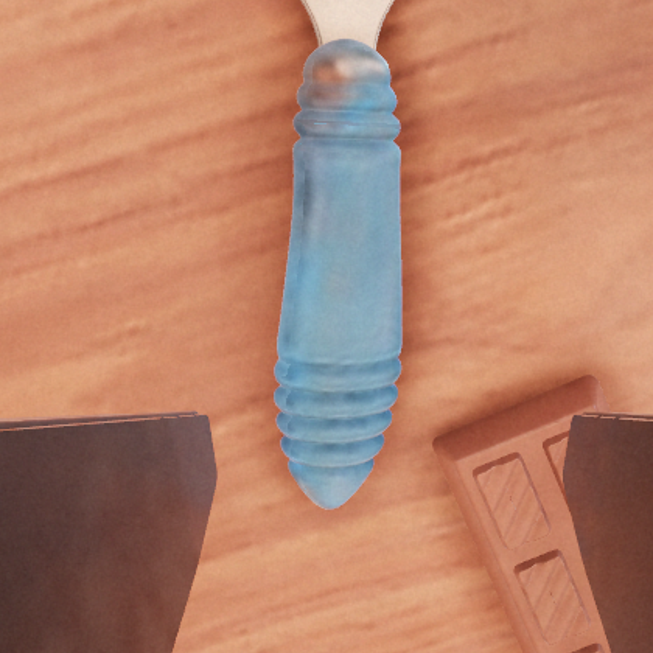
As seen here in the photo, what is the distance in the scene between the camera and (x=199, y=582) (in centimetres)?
16.9

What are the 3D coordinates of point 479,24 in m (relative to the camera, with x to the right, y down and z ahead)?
(0.028, -0.055, 0.140)

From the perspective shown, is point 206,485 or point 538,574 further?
point 538,574

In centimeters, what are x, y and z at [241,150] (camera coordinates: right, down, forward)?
(-1.6, -3.3, 14.8)

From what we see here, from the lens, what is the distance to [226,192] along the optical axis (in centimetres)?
15.0

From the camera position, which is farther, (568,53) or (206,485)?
(568,53)

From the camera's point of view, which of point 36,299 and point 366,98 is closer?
point 366,98

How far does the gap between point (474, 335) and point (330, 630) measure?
2.67 inches

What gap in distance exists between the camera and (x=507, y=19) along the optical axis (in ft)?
0.458

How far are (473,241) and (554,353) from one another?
0.027m

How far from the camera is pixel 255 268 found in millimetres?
153

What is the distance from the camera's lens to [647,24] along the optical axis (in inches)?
5.45

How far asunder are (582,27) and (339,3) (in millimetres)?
44

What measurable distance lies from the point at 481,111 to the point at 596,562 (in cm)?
8.4

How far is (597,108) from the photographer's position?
0.467ft

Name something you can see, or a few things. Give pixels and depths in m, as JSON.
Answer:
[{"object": "blue handled utensil", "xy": [333, 422], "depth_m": 0.144}]

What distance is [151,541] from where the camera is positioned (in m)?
0.082

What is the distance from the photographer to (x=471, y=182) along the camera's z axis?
0.483ft
